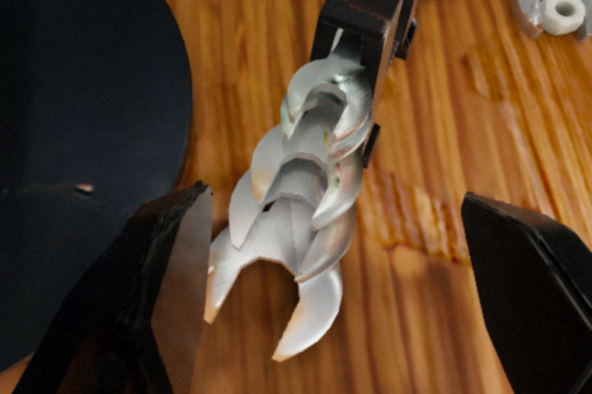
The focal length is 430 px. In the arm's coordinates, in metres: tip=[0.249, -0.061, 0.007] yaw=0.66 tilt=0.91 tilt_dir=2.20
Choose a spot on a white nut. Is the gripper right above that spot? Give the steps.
White nut: pixel (571, 9)
Going straight down, the gripper lands at: (328, 204)
Gap right in the image ≈ 0.101 m
Gap up in the image ≈ 0.094 m
Image right, in the arm's axes = (cos(yaw), sin(yaw)) = (cos(0.66), sin(0.66)) = (0.790, 0.613)
Image up, in the arm's axes = (-sin(yaw), cos(yaw)) = (-0.613, 0.790)
Move = gap right × image right + gap up × image up = 0.101 × (0.790, 0.613) + 0.094 × (-0.613, 0.790) = (0.022, 0.136) m
New position = tip + move = (0.249, -0.061) + (0.022, 0.136) = (0.271, 0.075) m
Length of the move = √(0.022² + 0.136²) = 0.138 m
Lined up (within 0.02 m)? 0.138 ≥ 0.02, so no
